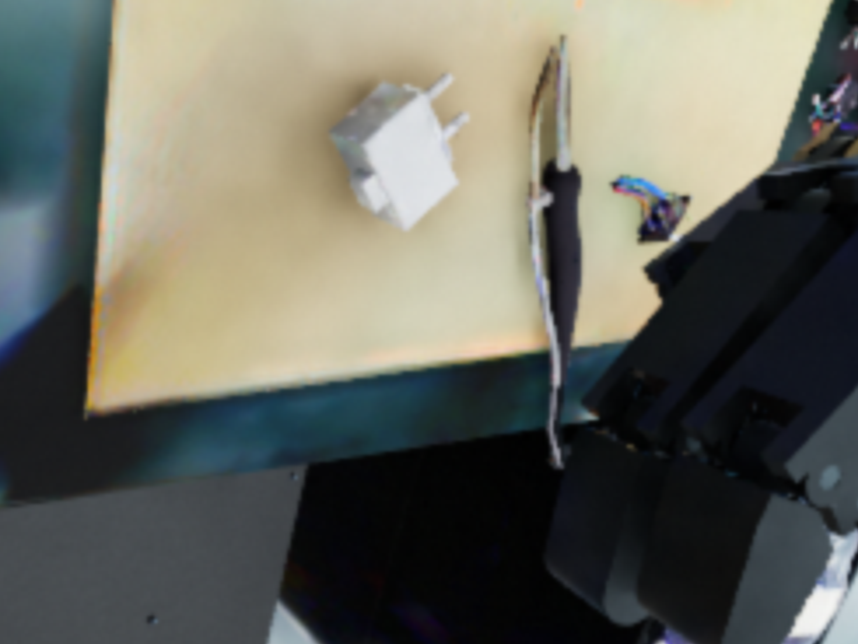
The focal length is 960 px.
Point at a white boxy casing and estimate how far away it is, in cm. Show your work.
Location: (372, 148)
Edges: (368, 97), (449, 188)
Span in pixels = √((449 − 368)² + (188 − 97)²) = 122 px
True span ≈ 4.8 cm
Distance from the camera = focal length × true span ÷ span in pixels = 960 × 4.8 ÷ 122 = 37.8 cm
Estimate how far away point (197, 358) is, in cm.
39.2
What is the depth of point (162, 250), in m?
0.360
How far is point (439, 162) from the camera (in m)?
0.384
